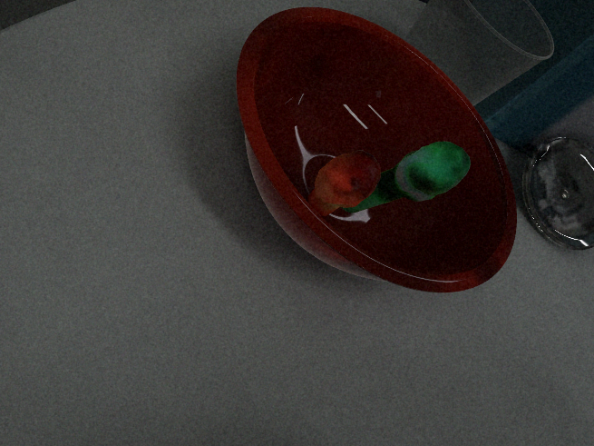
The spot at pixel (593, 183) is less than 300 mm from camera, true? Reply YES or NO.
NO.
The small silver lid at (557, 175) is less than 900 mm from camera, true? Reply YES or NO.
YES.
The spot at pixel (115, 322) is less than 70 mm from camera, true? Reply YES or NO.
NO.
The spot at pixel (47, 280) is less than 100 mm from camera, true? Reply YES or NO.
NO.
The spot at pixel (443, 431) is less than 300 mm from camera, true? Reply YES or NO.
YES.
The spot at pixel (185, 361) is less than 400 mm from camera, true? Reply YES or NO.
YES.
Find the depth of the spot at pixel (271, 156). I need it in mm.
169 mm.
